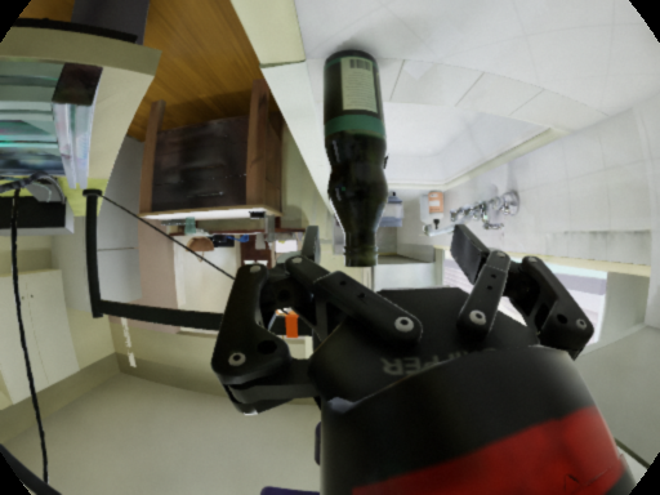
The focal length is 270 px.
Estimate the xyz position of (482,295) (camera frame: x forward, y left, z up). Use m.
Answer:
(0.084, -0.055, -0.017)

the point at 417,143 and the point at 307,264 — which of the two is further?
the point at 417,143

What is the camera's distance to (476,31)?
0.588 feet

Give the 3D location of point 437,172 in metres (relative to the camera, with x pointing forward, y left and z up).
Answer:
(1.042, -0.457, 0.320)

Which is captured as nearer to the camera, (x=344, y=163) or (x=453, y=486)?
(x=453, y=486)

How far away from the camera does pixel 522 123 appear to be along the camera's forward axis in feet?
1.53

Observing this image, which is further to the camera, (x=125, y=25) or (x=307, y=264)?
(x=125, y=25)

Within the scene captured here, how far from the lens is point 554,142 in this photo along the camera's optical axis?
0.41 m

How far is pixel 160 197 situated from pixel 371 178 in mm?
1873

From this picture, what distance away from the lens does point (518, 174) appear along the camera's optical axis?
56.7cm

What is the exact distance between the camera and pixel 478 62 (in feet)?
0.76

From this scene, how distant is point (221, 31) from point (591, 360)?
5.740 ft

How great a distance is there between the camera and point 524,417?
0.03 m

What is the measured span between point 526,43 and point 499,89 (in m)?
0.11

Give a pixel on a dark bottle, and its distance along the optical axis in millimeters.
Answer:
(347,106), 234 millimeters

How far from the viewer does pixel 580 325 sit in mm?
67

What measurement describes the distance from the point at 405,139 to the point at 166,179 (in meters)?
1.59

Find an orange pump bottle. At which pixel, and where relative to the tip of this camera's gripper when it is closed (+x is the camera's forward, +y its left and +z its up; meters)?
[432,199], offset (0.940, -0.418, 0.202)

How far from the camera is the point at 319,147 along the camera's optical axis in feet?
1.86
